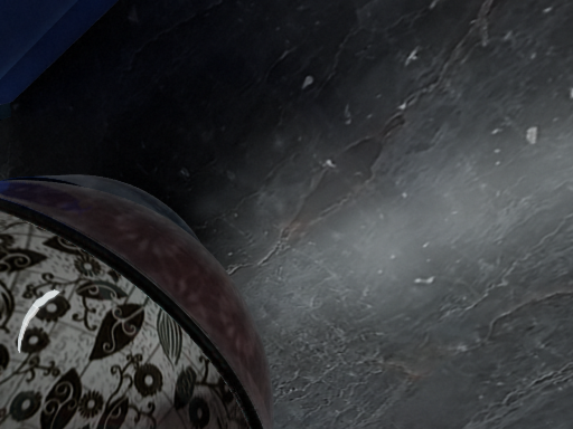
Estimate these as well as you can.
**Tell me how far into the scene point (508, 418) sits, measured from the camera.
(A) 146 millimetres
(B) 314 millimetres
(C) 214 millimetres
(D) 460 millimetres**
C

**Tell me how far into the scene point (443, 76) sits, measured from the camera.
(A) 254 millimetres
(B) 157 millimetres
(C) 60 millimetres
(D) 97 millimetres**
B

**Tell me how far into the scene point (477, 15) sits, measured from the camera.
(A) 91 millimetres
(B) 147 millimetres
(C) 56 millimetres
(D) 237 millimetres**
B

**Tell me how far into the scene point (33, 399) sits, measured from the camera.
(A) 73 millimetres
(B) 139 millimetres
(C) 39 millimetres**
B

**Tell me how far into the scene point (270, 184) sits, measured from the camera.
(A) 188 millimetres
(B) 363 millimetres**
A

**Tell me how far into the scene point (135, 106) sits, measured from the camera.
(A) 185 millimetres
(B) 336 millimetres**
A

